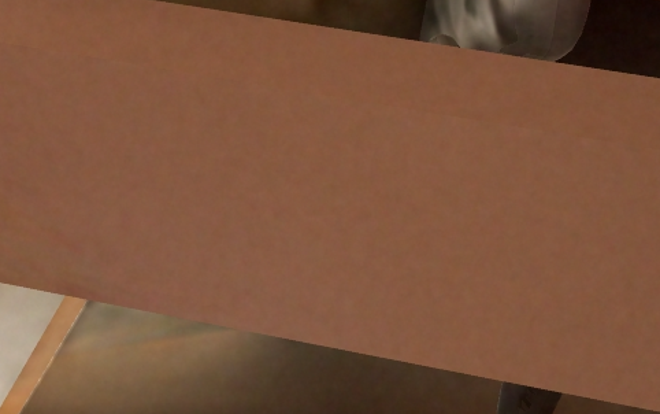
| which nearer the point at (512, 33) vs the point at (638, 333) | point at (638, 333) |
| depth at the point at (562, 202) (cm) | 67.7 |
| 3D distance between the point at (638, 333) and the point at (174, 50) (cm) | 12.1 |
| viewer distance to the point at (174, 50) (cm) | 69.9 |
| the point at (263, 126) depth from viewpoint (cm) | 69.5 |
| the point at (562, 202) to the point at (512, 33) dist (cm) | 27.9 |
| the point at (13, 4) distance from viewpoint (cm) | 71.7 |
